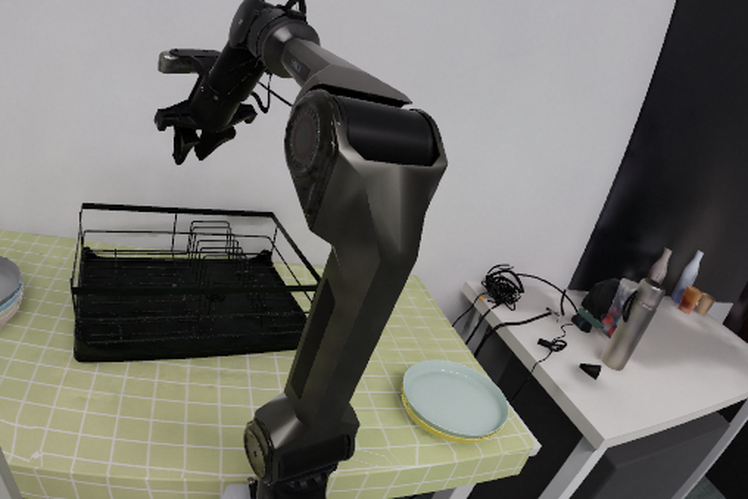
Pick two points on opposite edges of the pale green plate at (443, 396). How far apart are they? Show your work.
True size: about 18.3 cm
Edges: (403, 382), (507, 417)
Apparent size = sqrt((507 - 403)^2 + (417 - 382)^2) = 110 px
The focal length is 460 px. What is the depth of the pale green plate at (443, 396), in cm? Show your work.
Depth = focal length * true size / apparent size = 460 * 18.3 / 110 = 76.5 cm
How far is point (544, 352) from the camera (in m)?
1.004
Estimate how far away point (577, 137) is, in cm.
117.9
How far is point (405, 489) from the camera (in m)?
0.607
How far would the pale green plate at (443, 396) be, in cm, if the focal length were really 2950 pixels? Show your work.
Depth = focal length * true size / apparent size = 2950 * 18.3 / 110 = 490.8 cm
